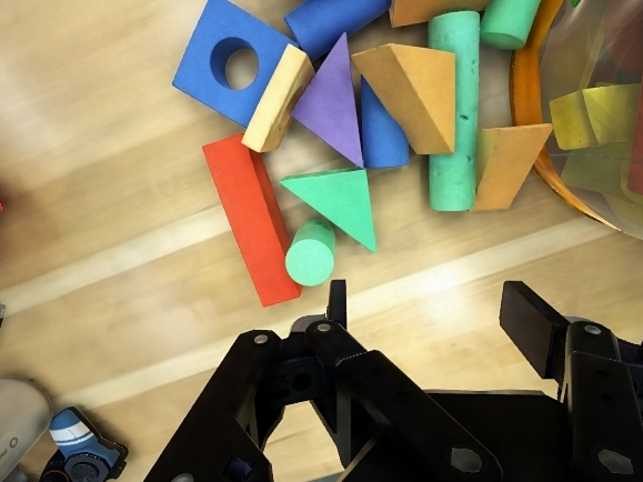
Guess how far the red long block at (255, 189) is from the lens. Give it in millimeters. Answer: It's roughly 315 millimeters from the lens.
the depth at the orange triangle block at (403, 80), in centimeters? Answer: Around 25.2 centimeters.
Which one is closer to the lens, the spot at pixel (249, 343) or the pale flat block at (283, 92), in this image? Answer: That would be the spot at pixel (249, 343).
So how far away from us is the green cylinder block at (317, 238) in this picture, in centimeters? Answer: Approximately 29.4 centimeters.
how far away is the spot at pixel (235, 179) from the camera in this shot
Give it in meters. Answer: 0.313 meters from the camera.
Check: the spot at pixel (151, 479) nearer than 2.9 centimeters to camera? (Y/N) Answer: N.
